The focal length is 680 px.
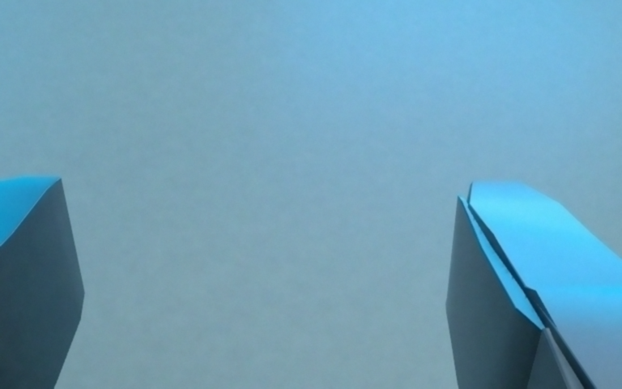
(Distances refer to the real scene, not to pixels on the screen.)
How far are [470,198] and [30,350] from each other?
5.7cm

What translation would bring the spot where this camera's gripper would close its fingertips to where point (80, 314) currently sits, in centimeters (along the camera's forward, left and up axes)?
(0.1, 2.6, -1.3)

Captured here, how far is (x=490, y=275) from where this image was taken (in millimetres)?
72

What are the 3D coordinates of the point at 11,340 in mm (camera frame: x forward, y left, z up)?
(76, 34, -17)

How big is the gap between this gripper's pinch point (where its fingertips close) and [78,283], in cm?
2.8

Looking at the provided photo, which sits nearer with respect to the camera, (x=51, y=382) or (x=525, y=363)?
(x=525, y=363)

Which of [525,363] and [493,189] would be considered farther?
[493,189]

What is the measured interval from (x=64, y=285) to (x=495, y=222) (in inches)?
2.26

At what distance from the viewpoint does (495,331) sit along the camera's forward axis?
0.070m

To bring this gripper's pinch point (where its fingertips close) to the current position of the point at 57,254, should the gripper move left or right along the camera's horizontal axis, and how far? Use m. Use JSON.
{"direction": "left", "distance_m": 0.026}

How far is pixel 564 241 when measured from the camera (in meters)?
0.074

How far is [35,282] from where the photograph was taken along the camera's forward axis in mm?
82

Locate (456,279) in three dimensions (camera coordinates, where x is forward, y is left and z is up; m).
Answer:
(0.090, -0.019, -0.011)

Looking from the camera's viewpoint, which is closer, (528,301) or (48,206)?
(528,301)

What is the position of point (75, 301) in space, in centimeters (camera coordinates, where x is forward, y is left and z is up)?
(9.6, 3.4, -1.5)

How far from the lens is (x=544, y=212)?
82 millimetres

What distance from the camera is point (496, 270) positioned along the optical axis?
71 mm

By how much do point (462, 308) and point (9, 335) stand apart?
0.177 feet

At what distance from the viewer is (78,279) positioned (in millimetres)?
99

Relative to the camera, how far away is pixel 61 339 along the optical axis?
91mm

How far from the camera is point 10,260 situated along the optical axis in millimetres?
76
